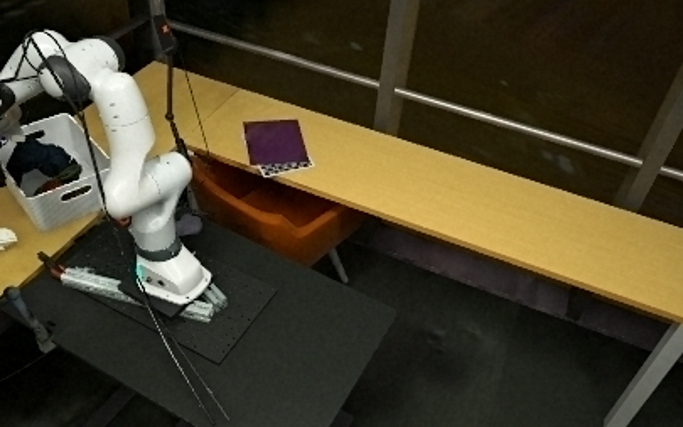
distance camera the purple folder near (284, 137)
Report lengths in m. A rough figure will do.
2.5
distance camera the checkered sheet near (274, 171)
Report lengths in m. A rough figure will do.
2.3
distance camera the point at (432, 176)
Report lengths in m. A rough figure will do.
2.4
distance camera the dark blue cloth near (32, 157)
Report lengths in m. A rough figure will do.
2.1
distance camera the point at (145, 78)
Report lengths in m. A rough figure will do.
2.8
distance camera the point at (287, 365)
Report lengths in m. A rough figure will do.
1.7
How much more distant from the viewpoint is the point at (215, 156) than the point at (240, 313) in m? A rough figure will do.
0.6
